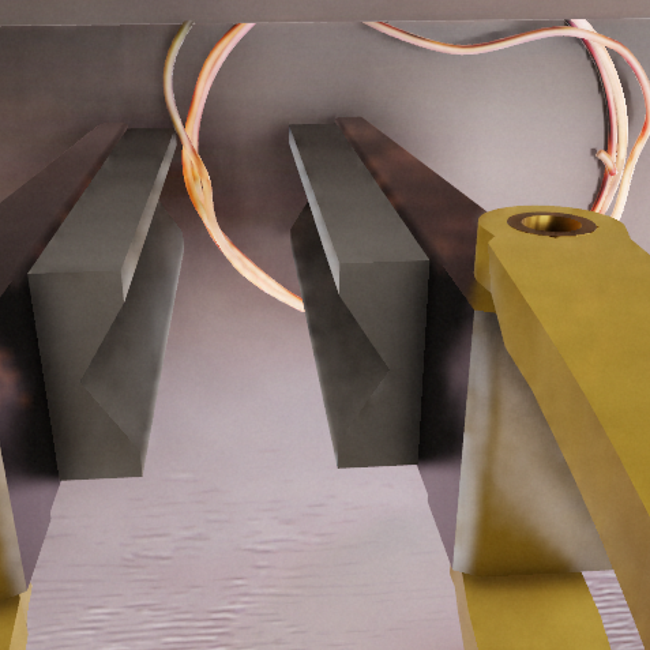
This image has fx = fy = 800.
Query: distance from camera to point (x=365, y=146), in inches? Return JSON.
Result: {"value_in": 4.2}
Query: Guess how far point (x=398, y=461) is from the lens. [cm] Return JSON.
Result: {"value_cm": 7.5}
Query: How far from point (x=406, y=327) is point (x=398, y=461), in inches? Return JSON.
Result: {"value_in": 0.5}
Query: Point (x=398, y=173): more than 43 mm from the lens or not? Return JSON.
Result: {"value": true}
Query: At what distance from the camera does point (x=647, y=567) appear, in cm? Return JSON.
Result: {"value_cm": 2.7}
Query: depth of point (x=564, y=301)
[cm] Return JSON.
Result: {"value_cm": 4.4}
